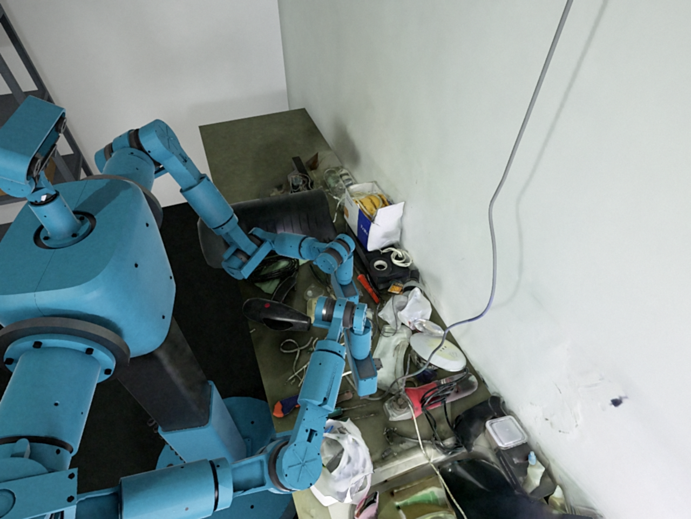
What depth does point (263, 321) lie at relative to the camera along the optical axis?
4.324 ft

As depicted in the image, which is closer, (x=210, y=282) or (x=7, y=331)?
(x=7, y=331)

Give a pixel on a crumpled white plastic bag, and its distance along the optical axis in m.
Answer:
(408, 307), 1.324 m

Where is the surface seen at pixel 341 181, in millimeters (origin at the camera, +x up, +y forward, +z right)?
(355, 1838, -19)

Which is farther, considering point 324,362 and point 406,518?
point 406,518

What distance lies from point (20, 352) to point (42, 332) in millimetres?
51

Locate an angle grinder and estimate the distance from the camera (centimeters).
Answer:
(397, 404), 108.9 centimeters

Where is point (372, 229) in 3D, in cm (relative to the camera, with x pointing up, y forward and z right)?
(10.9, 145.5, 9.9)

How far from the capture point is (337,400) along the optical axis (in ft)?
3.85

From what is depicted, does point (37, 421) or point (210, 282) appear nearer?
point (37, 421)

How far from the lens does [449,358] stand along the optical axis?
4.007 ft

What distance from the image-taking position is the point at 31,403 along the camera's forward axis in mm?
507

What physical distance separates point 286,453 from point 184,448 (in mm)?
699

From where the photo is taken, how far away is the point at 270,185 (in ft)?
6.13

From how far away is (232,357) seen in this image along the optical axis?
7.219 feet

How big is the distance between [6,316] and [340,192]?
1341 mm

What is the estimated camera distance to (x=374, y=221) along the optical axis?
1.42 meters

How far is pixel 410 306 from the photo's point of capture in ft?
4.35

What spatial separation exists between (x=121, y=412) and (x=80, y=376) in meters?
1.72
